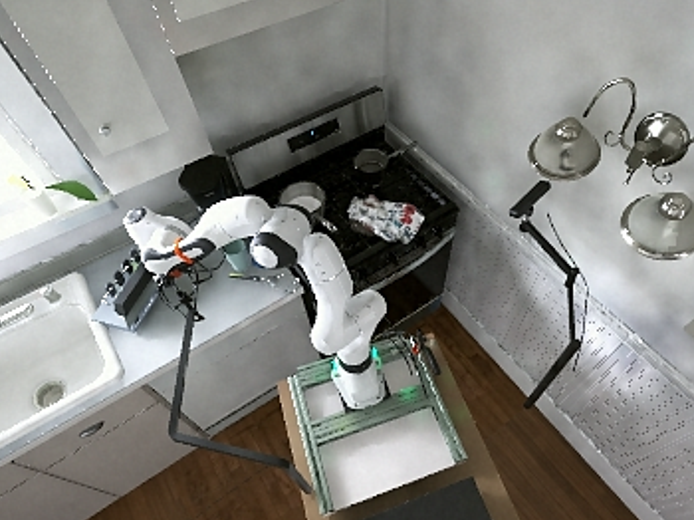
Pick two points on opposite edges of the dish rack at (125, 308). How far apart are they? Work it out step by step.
Physical size ≈ 16.5 cm
Edge pixels: (109, 281), (150, 307)
Size in the image = sqrt((150 - 109)^2 + (307 - 281)^2) = 49 px
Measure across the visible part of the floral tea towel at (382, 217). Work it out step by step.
Physical size ≈ 30.6 cm
Edge pixels: (349, 209), (420, 227)
Size in the image = sqrt((420 - 349)^2 + (227 - 209)^2) = 73 px
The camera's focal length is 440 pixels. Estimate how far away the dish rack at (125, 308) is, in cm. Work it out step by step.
Depth = focal length * physical size / size in the image = 440 * 16.5 / 49 = 148.2 cm
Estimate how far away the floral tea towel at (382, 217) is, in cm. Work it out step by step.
Depth = focal length * physical size / size in the image = 440 * 30.6 / 73 = 184.4 cm
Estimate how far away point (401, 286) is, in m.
2.178
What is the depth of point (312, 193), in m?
1.911
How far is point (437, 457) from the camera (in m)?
1.503
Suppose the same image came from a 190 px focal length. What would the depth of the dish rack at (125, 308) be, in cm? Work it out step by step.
Depth = focal length * physical size / size in the image = 190 * 16.5 / 49 = 64.0 cm
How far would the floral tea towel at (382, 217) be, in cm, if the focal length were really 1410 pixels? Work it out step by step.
Depth = focal length * physical size / size in the image = 1410 * 30.6 / 73 = 591.0 cm
